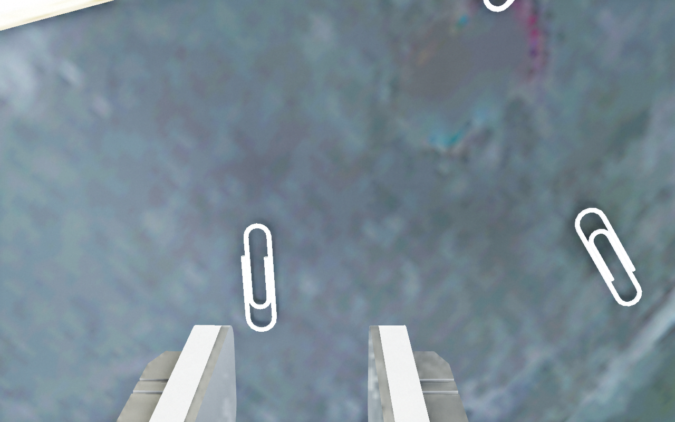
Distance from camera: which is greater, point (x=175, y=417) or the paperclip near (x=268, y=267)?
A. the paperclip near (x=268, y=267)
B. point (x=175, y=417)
A
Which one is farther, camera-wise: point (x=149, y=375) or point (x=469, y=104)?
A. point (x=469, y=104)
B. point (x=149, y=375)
A
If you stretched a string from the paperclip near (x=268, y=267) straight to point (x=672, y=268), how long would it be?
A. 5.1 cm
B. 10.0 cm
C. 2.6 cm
B
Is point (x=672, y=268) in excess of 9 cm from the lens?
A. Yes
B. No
A
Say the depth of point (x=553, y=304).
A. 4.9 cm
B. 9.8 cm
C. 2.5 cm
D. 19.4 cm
D
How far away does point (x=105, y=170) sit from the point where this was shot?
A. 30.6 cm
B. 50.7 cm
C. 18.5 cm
C
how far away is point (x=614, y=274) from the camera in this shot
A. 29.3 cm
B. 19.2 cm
B
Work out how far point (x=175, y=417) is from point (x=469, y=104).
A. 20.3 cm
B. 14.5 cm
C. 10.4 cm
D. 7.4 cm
C
